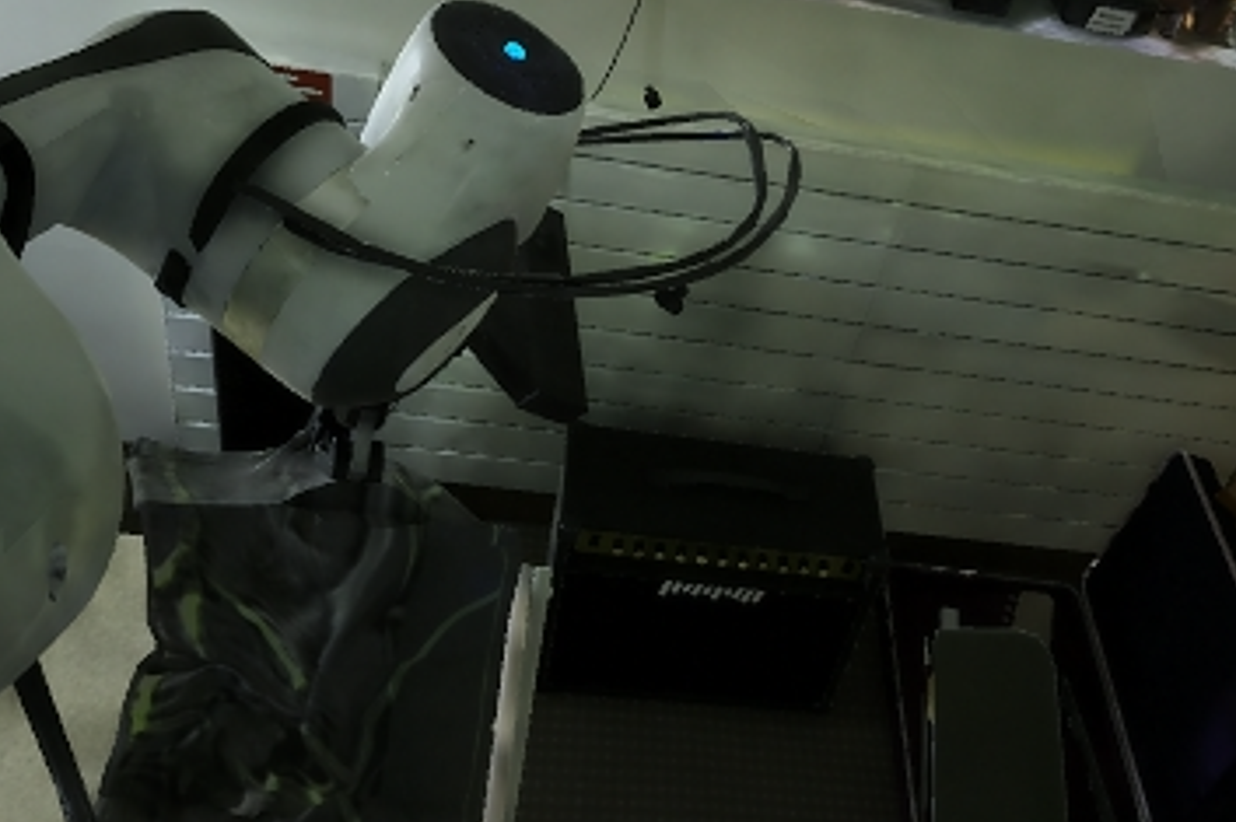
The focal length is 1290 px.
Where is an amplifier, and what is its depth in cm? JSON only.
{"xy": [646, 529], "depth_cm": 182.1}
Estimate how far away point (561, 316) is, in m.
0.70
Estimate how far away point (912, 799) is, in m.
1.94
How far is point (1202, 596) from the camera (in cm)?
198.1
